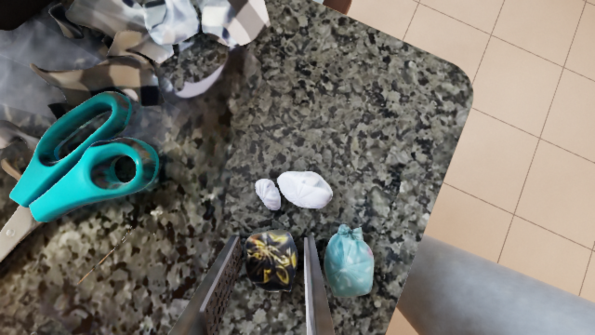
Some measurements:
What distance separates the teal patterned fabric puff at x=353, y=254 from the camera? About 11.7 cm.
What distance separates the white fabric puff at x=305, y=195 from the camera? About 11.8 cm.
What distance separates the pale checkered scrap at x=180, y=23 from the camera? About 13.8 cm.
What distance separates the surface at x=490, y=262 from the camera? About 26.3 cm.
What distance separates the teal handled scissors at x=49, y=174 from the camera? About 12.2 cm.
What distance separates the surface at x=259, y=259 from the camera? About 12.3 cm.
